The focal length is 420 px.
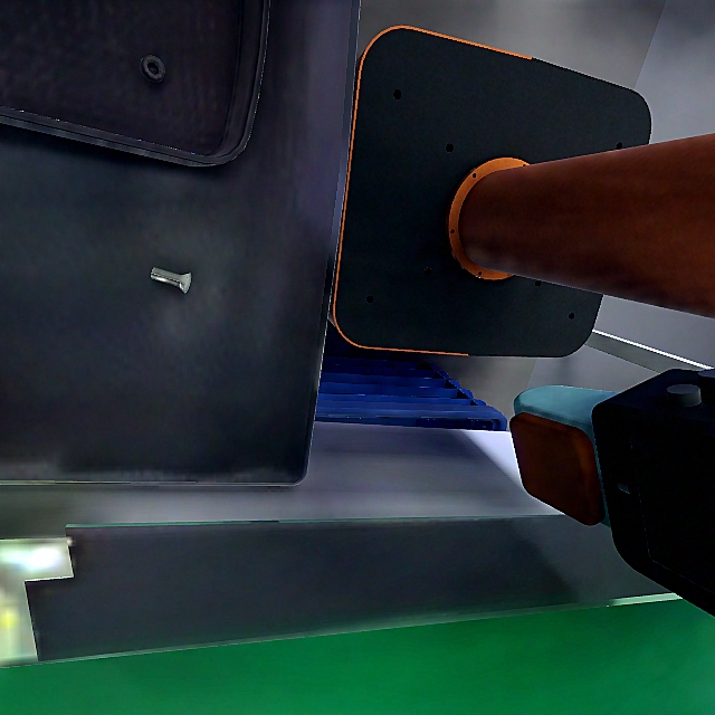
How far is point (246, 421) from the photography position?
16.3cm

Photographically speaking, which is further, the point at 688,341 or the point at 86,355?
the point at 688,341

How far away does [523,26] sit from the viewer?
0.867 meters

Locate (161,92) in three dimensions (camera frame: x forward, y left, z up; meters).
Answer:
(0.115, 0.054, 0.073)

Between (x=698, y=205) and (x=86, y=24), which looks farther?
(x=698, y=205)

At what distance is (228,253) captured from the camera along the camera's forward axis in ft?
0.467

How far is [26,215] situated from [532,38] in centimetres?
108.9

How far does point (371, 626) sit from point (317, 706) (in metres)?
0.105

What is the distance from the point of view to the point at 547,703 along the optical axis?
0.990 ft

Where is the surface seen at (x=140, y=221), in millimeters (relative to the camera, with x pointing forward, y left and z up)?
(133, 69, 43)

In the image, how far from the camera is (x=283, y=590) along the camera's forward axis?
16.4 cm

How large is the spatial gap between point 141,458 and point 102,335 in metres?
0.049

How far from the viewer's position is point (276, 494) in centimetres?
17.7

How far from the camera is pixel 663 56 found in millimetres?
964

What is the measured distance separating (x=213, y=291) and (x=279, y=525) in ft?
0.291

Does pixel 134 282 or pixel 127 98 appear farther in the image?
pixel 134 282

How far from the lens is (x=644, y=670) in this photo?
323 mm

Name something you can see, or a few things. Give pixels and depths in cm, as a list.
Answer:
- small silver screw (161,276): 13.5 cm
